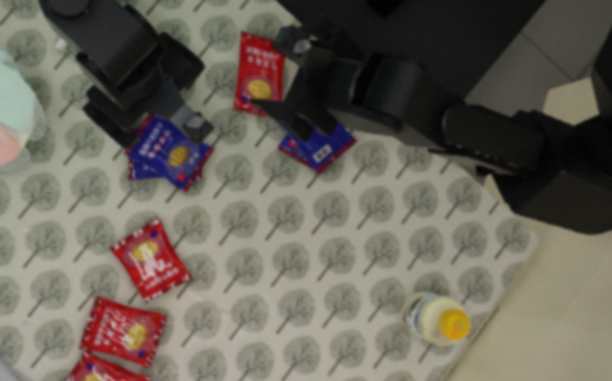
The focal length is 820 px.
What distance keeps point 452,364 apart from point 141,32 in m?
0.68

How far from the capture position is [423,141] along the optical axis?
84.7 cm

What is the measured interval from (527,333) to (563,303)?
59mm

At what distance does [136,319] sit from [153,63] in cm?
37.7

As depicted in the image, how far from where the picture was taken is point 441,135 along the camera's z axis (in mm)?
834

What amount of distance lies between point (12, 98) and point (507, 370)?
663 mm

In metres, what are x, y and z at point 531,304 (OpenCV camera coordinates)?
(0.291, 0.148, 1.073)

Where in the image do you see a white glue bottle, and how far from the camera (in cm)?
(425, 324), 102.4 cm

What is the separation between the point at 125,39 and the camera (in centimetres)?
77.0

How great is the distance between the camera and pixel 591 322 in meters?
0.92

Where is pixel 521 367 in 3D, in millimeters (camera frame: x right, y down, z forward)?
(255, 210, 984)

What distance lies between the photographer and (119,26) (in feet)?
2.52

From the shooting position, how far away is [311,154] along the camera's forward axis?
108.8 cm

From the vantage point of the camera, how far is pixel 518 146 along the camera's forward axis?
0.89 m

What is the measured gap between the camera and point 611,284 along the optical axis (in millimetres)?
948

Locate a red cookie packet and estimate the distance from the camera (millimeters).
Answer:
[108, 330], 1039 millimeters
